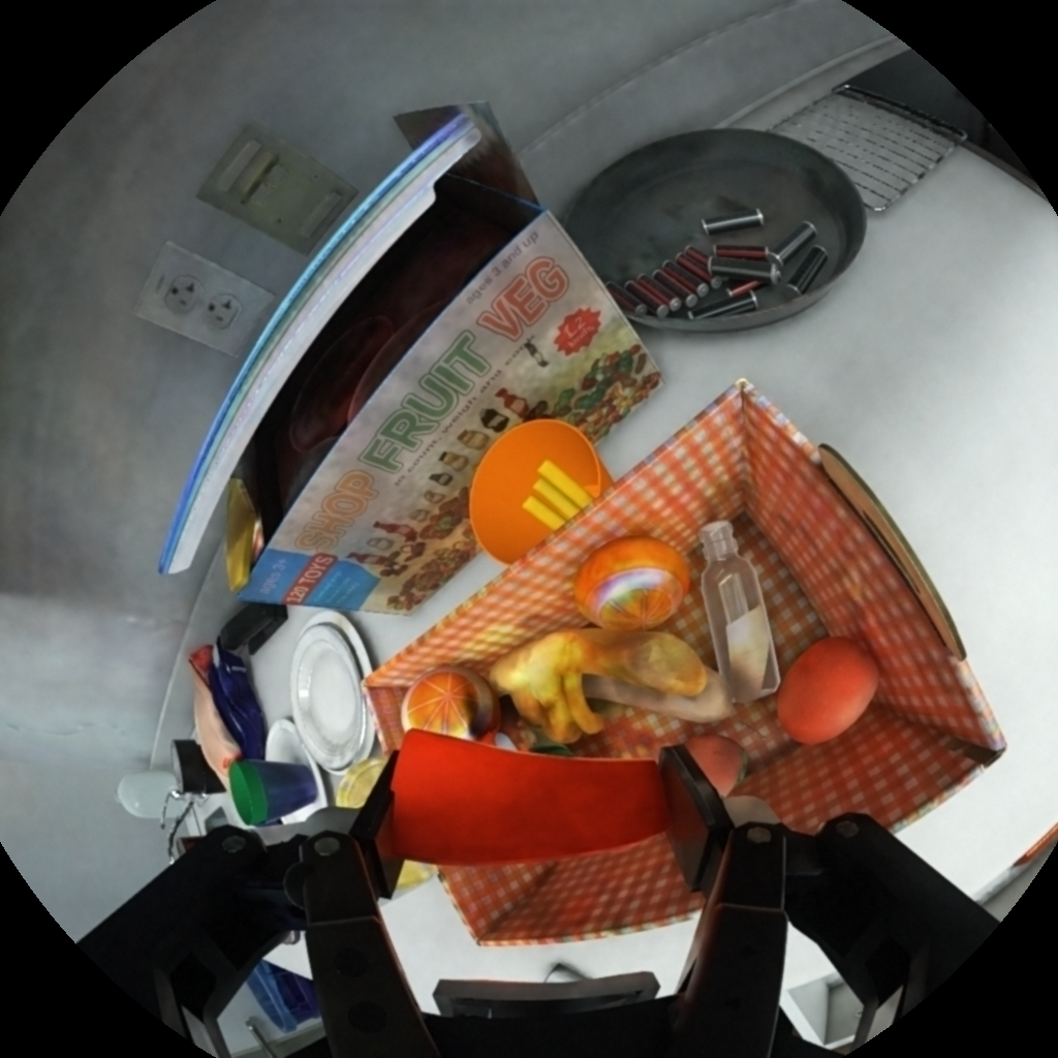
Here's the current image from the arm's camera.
Operator: Check whether the toy orange located at (614,588) measures more than 2.5 cm from side to side.
Robot: Yes.
Operator: Estimate the distance that separates the toy banana located at (557,672) and the toy orange located at (614,588). Answer in cm. Round it.
Robot: About 6 cm.
